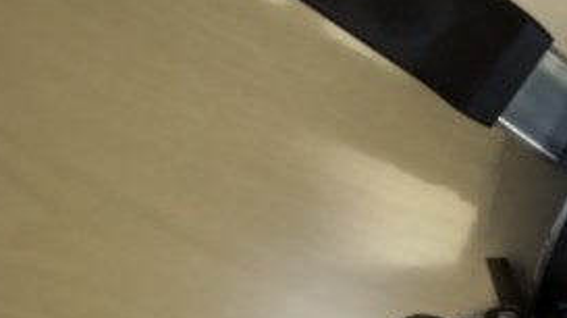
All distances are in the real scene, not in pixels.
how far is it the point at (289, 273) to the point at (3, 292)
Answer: About 12.4 centimeters, straight-line.
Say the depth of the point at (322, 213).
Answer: Maybe 22.4 centimeters.
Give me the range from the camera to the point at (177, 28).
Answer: Somewhere near 22.3 centimeters.
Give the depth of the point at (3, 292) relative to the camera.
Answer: Approximately 26.8 centimeters.
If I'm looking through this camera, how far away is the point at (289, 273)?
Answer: 23.3 centimeters or so.
